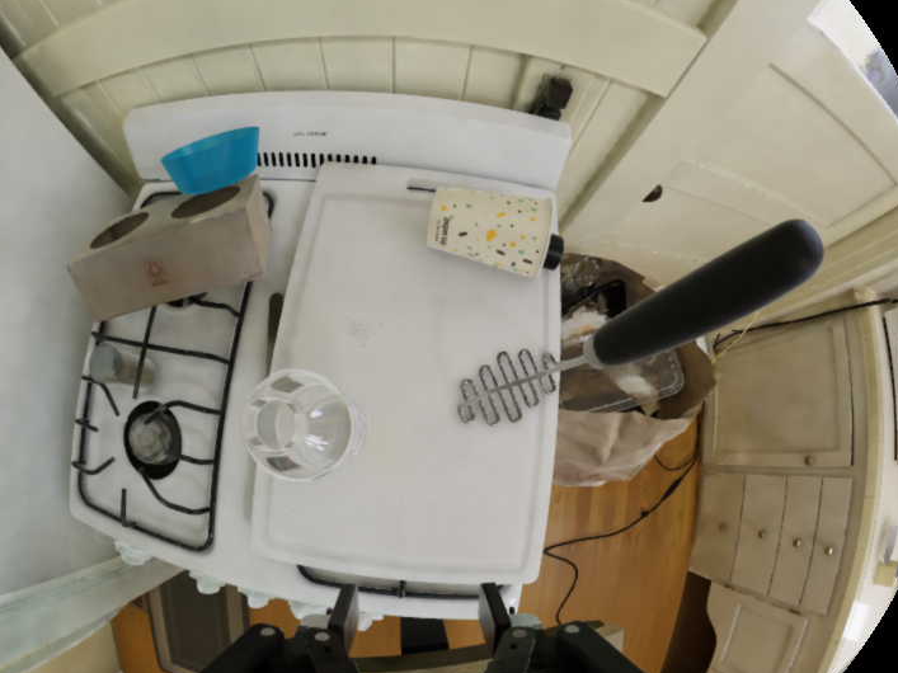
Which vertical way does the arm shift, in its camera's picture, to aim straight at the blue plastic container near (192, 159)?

Up

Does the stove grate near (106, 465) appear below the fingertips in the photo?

No

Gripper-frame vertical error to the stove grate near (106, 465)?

1.2 centimetres down

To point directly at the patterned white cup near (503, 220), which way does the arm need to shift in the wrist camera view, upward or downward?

Up

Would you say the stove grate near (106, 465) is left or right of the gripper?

Left

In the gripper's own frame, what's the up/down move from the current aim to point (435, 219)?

25.0 centimetres up

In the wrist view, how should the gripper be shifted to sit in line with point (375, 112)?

4.7 centimetres left / 39.4 centimetres up

